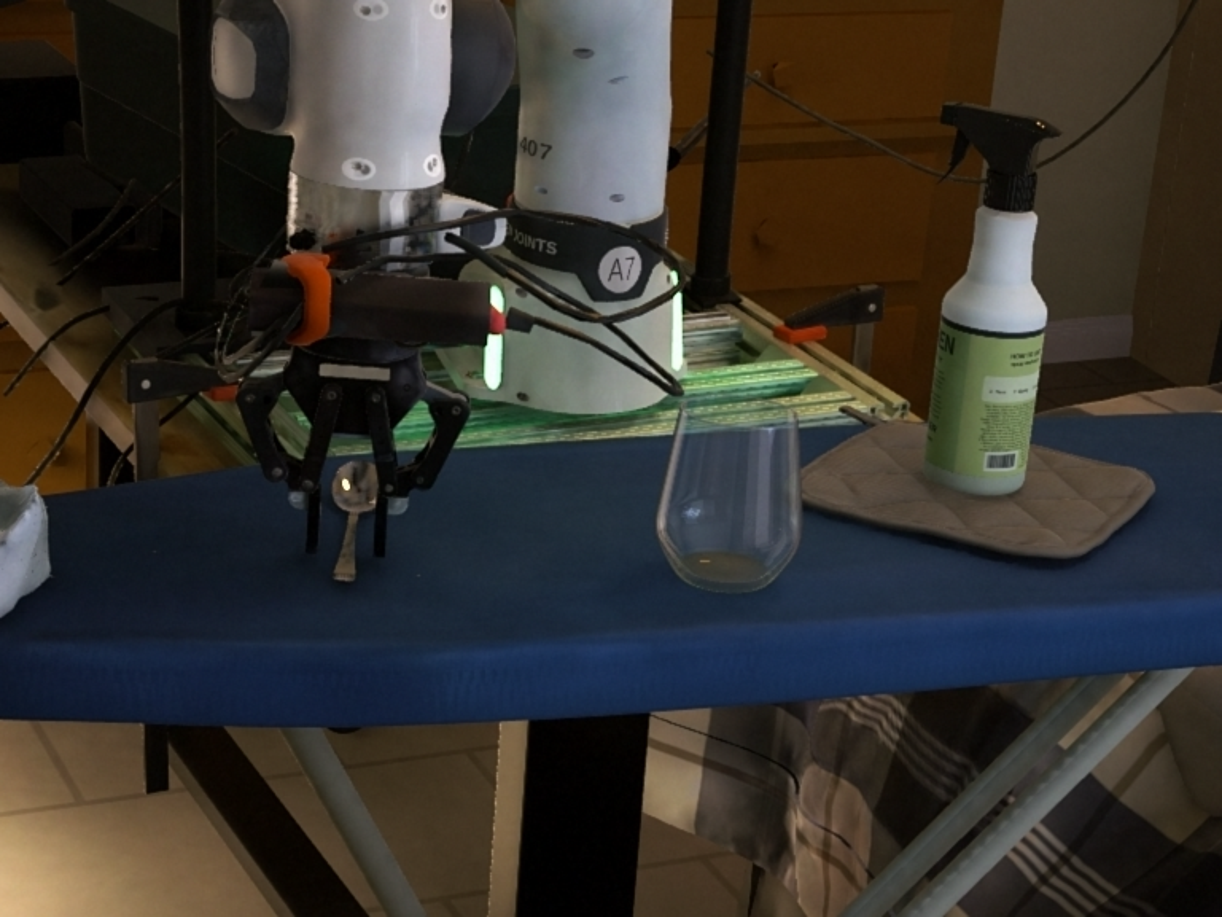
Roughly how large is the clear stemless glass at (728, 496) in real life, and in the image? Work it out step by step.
Physical span ≈ 12.2 cm
Edges: (728, 394), (728, 591)
Span in the image = 591 - 394 = 197 px
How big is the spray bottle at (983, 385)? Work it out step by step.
Physical span ≈ 18.6 cm
Edges: (969, 493), (1007, 212)
Span in the image = sqrt((1007 - 969)^2 + (493 - 212)^2) = 284 px
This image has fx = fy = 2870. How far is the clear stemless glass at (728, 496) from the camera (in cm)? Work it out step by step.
Depth = focal length * physical span / span in the image = 2870 * 12.2 / 197 = 177.7 cm
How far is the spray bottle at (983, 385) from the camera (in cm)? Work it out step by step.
Depth = focal length * physical span / span in the image = 2870 * 18.6 / 284 = 188.0 cm
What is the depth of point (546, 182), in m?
2.070
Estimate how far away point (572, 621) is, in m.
1.636
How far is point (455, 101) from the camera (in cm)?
169.5
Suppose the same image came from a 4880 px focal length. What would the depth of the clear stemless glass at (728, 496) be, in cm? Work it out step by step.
Depth = focal length * physical span / span in the image = 4880 * 12.2 / 197 = 302.2 cm
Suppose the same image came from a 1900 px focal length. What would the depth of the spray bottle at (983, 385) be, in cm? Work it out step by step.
Depth = focal length * physical span / span in the image = 1900 * 18.6 / 284 = 124.4 cm
